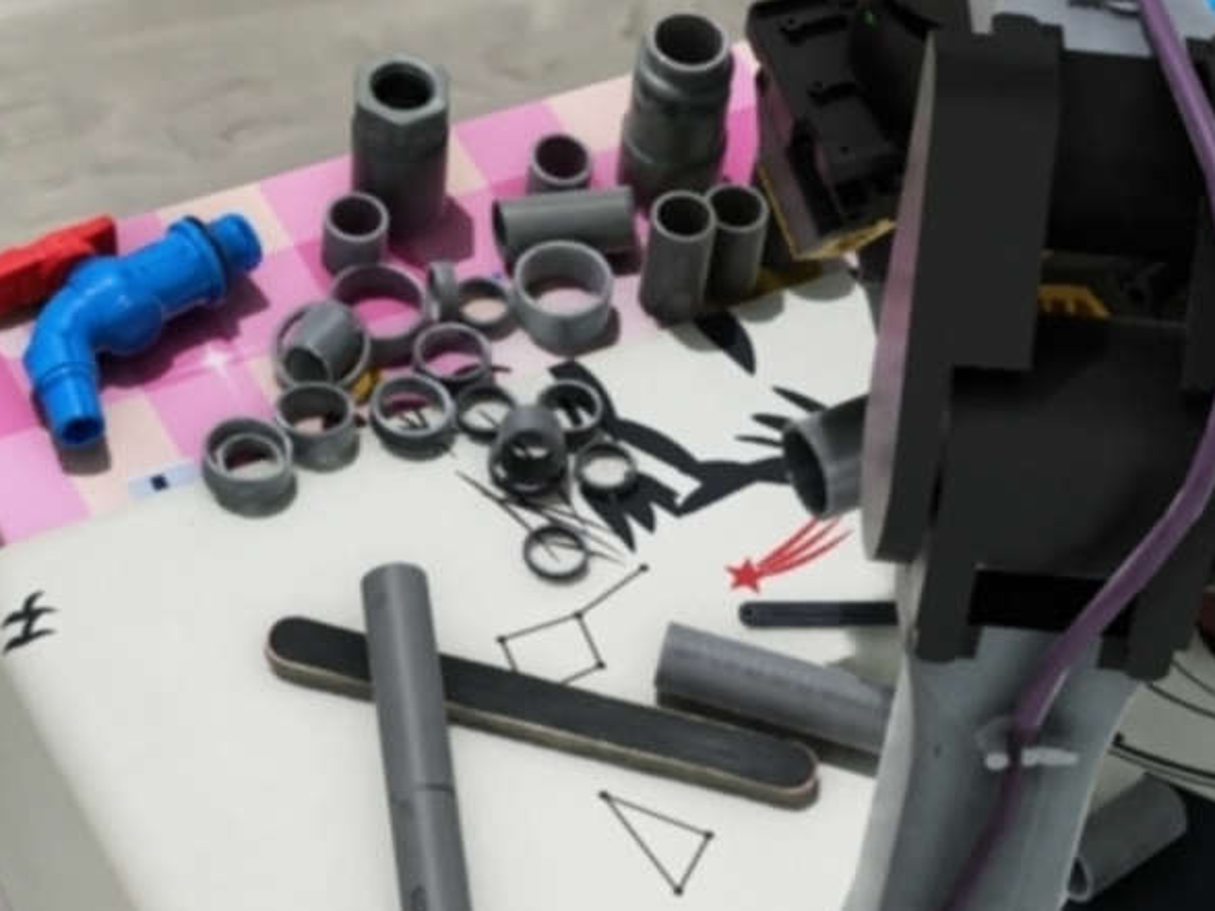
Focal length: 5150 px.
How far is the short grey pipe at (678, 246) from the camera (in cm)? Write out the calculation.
Physical size ~ 4.6 cm
Endpoints: (665, 321), (688, 192)
Size in pixels = sqrt((688 - 665)**2 + (321 - 192)**2) = 131 px
Distance from the camera = focal length * physical size / size in pixels = 5150 * 4.6 / 131 = 180.8 cm
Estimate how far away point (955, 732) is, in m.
1.25
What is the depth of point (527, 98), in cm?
220.3
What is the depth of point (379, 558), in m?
1.66
